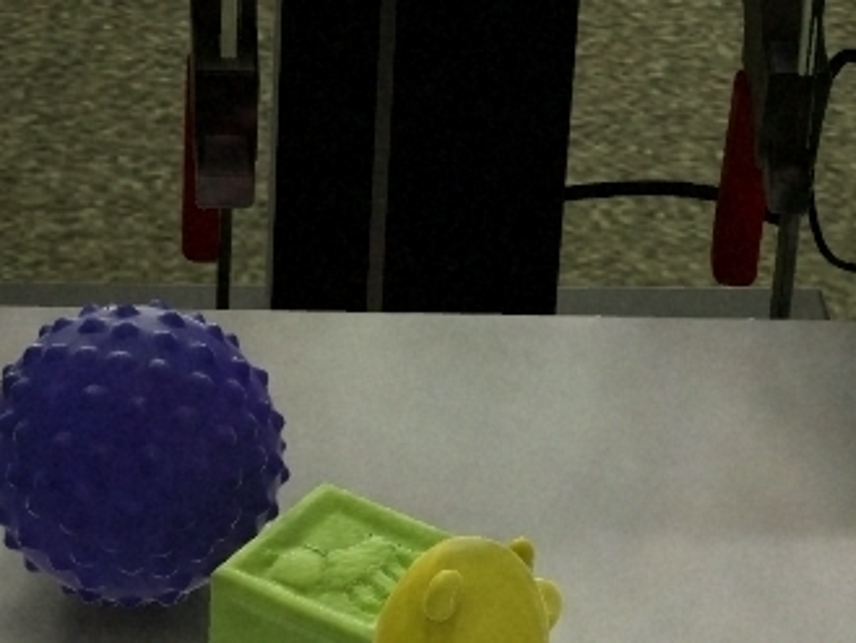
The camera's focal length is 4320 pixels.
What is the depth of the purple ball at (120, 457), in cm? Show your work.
Physical size ~ 8.2 cm
Edges: (19, 551), (239, 348)
Size in pixels = sqrt((239 - 19)**2 + (551 - 348)**2) = 299 px
Depth = focal length * physical size / size in pixels = 4320 * 8.2 / 299 = 118.5 cm
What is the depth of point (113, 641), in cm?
119.9
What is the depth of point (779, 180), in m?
1.361
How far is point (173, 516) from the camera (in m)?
1.166
